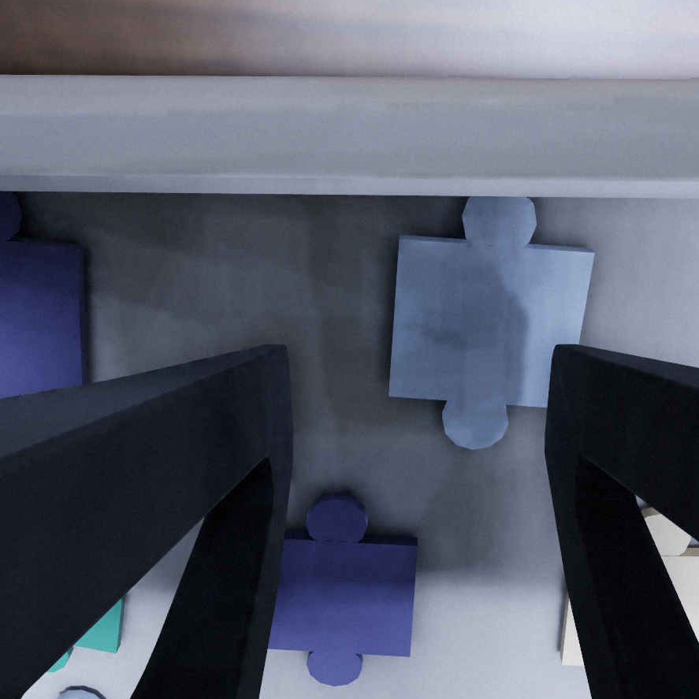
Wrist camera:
(1) Work out how far the surface at <489, 521> is from the camera's viewpoint.
A: 0.051 metres
B: 0.112 metres
C: 0.075 metres
Solution: B
(2) Work out how far the surface at <449, 455> is from the camera's viewpoint.
A: 0.221 metres
B: 0.928 metres
C: 0.108 metres
D: 0.453 metres
Solution: C
(3) Work out how far the surface at <106, 639> is from the camera's viewpoint.
A: 0.125 metres
B: 0.066 metres
Solution: A
(4) Work out how far the surface at <397, 410> is from the camera's viewpoint.
A: 0.106 metres
B: 0.214 metres
Solution: A
(5) Work out how far the surface at <124, 284> is from the camera's viewpoint.
A: 0.101 metres
B: 0.064 metres
Solution: A
(6) Work out how far the surface at <32, 689> is from the camera's viewpoint.
A: 0.051 metres
B: 0.083 metres
C: 0.136 metres
Solution: C
